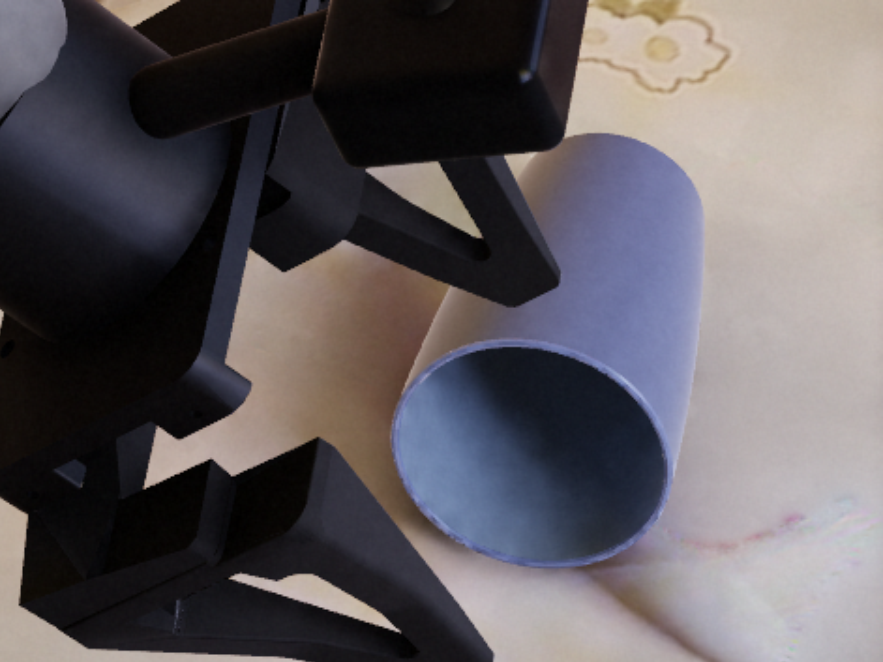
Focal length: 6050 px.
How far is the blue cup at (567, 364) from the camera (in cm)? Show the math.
Real size ≈ 11.8 cm
Endpoints: (489, 556), (657, 148)
Size in pixels = sqrt((657 - 489)^2 + (556 - 148)^2) = 441 px
Depth = focal length * real size / size in pixels = 6050 * 11.8 / 441 = 161.9 cm
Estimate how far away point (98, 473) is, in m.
1.131
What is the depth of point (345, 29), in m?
1.066
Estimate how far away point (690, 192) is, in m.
1.546
